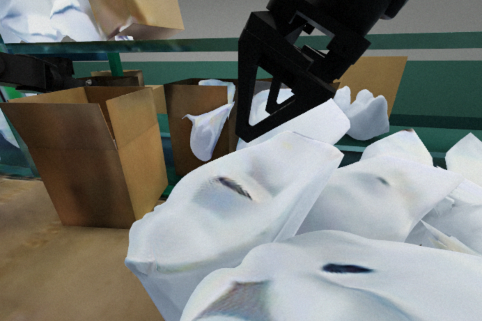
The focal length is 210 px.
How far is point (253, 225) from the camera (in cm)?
19.6
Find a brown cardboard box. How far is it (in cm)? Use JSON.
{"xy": [137, 172], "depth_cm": 43.7}
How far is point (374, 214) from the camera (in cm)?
21.8
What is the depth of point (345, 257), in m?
0.168
